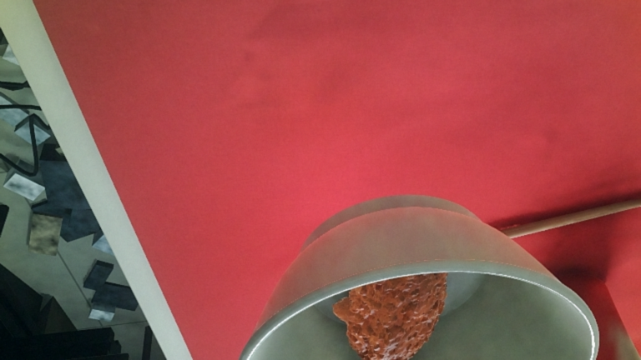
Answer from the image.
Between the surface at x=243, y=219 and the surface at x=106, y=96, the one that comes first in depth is the surface at x=106, y=96.
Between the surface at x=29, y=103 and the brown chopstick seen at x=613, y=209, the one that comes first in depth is the brown chopstick seen at x=613, y=209.
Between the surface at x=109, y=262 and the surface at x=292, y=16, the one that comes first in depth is the surface at x=292, y=16.
